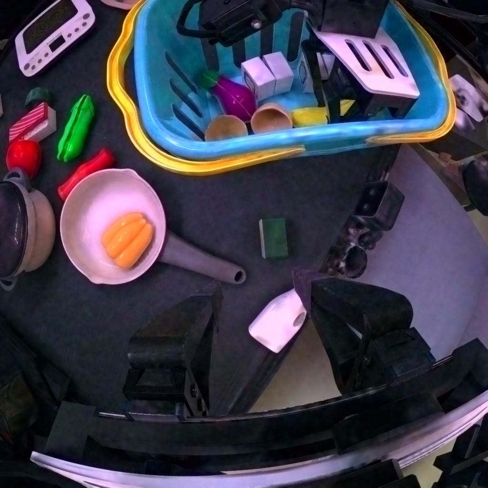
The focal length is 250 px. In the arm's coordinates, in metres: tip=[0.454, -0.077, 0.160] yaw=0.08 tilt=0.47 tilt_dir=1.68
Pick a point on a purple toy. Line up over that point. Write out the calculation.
Purple toy: at (230, 103)
Spot straight below the gripper: (250, 261)
Offset right in the image ~ -0.002 m
Offset up in the image ~ 0.158 m
Image right, in the arm's axes = (cos(yaw), sin(yaw)) = (cos(0.08), sin(0.08)) = (0.997, 0.080)
Image up, in the arm's axes = (-sin(yaw), cos(yaw)) = (-0.080, 0.997)
Move = offset right * image right + offset up * image up = -0.002 * (0.997, 0.080) + 0.158 * (-0.080, 0.997) = (-0.015, 0.157) m
Goal = tip + move = (0.454, -0.077) + (-0.015, 0.157) = (0.439, 0.080) m
Length of the move = sqrt((-0.015)**2 + 0.157**2) = 0.158 m
Lined up before moving (within 0.02 m)? 0.158 >= 0.02, so no
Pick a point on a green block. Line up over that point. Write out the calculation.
Green block: at (269, 229)
Spot straight below the gripper: (250, 261)
Offset right in the image ~ 0.020 m
Offset up in the image ~ 0.029 m
Image right, in the arm's axes = (cos(yaw), sin(yaw)) = (cos(0.08), sin(0.08)) = (0.997, 0.080)
Image up, in the arm's axes = (-sin(yaw), cos(yaw)) = (-0.080, 0.997)
Move = offset right * image right + offset up * image up = 0.020 * (0.997, 0.080) + 0.029 * (-0.080, 0.997) = (0.018, 0.031) m
Goal = tip + move = (0.454, -0.077) + (0.018, 0.031) = (0.472, -0.046) m
Length of the move = sqrt(0.018**2 + 0.031**2) = 0.036 m
Lined up before moving (within 0.02 m)? 0.036 >= 0.02, so no
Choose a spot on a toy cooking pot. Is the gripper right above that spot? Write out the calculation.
Toy cooking pot: at (39, 246)
Spot straight below the gripper: (250, 261)
Offset right in the image ~ -0.240 m
Offset up in the image ~ 0.042 m
Image right, in the arm's axes = (cos(yaw), sin(yaw)) = (cos(0.08), sin(0.08)) = (0.997, 0.080)
Image up, in the arm's axes = (-sin(yaw), cos(yaw)) = (-0.080, 0.997)
Move = offset right * image right + offset up * image up = -0.240 * (0.997, 0.080) + 0.042 * (-0.080, 0.997) = (-0.243, 0.023) m
Goal = tip + move = (0.454, -0.077) + (-0.243, 0.023) = (0.211, -0.054) m
Length of the move = sqrt((-0.243)**2 + 0.023**2) = 0.244 m
Lined up (within 0.02 m)? 0.244 >= 0.02, so no
